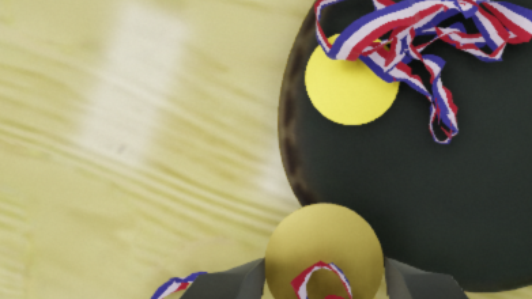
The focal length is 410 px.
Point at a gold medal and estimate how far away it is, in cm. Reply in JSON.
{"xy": [353, 246], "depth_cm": 13.5}
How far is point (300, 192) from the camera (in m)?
0.17
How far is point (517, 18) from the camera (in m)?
0.16
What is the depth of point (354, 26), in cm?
13.9
